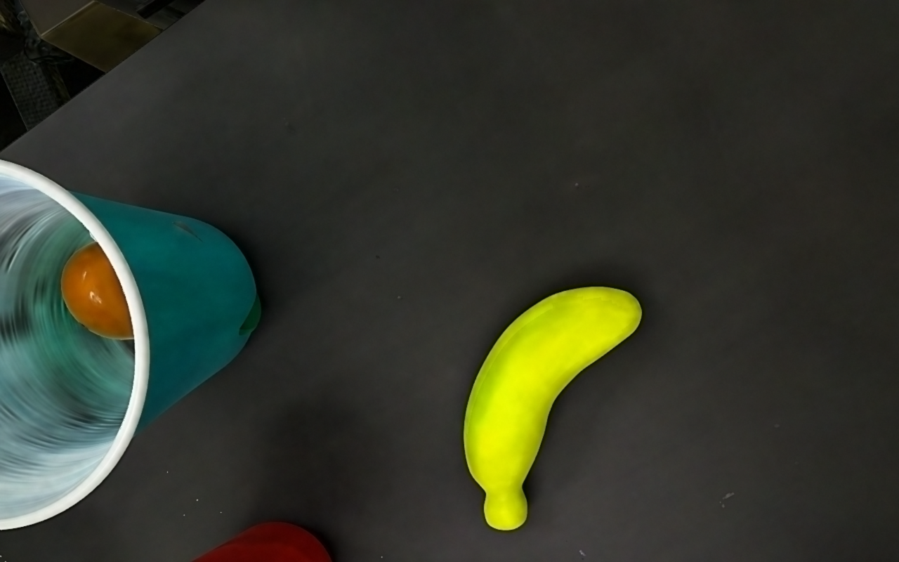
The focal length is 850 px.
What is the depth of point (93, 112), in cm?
33.0
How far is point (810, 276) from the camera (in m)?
0.294
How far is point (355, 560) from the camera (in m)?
0.329
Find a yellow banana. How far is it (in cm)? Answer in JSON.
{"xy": [558, 348], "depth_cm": 28.2}
